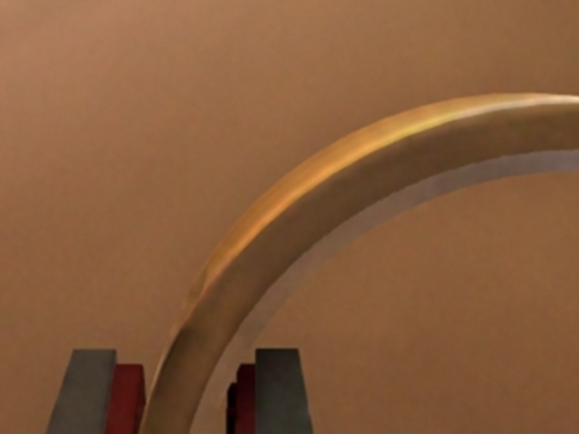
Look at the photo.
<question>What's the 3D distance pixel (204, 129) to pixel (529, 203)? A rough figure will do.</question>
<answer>Around 5 centimeters</answer>
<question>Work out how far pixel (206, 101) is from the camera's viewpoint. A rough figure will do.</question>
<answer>Around 16 centimeters</answer>
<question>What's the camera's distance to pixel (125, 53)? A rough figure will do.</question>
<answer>Around 16 centimeters</answer>
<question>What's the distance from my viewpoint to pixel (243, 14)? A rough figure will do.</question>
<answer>Around 16 centimeters</answer>
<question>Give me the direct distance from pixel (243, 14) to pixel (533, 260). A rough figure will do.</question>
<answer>Around 6 centimeters</answer>
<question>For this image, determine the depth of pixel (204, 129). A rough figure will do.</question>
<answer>Around 16 centimeters</answer>
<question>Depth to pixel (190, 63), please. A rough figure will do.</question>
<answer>Around 16 centimeters</answer>
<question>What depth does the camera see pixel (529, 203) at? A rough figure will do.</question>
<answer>Around 16 centimeters</answer>
